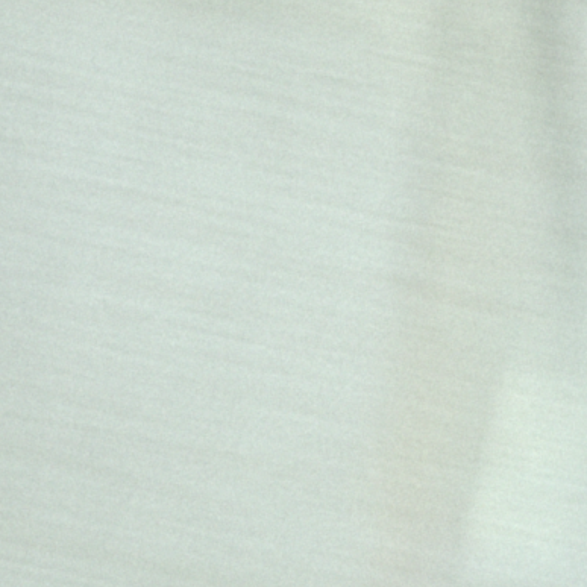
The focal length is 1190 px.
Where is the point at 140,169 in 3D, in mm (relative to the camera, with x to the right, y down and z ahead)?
(-48, -39, 389)

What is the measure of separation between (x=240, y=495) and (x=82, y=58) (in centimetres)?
15.4

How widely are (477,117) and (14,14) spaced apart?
0.509 ft

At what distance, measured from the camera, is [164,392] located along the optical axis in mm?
362

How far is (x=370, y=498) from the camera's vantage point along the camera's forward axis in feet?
1.15

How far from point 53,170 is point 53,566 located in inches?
4.93

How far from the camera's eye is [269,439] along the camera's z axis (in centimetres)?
35.7

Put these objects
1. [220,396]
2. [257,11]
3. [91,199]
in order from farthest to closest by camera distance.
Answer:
[257,11] → [91,199] → [220,396]

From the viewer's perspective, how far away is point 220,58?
403mm

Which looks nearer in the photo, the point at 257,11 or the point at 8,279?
the point at 8,279

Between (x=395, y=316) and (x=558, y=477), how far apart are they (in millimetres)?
71

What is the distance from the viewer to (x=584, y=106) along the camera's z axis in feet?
1.30

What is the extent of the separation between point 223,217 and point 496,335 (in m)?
0.09

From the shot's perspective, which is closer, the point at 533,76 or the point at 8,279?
the point at 8,279

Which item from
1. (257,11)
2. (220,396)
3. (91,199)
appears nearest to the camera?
(220,396)

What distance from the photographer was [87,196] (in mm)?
385

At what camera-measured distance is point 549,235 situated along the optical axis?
38.1cm

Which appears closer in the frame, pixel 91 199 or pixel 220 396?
pixel 220 396

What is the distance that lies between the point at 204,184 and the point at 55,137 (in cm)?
5.0

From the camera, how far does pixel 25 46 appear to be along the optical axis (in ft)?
1.33

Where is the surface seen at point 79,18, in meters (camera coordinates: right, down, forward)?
(-0.070, -0.089, 0.408)

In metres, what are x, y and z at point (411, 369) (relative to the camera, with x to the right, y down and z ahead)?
(0.036, 0.023, 0.365)

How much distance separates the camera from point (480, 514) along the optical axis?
0.35 metres
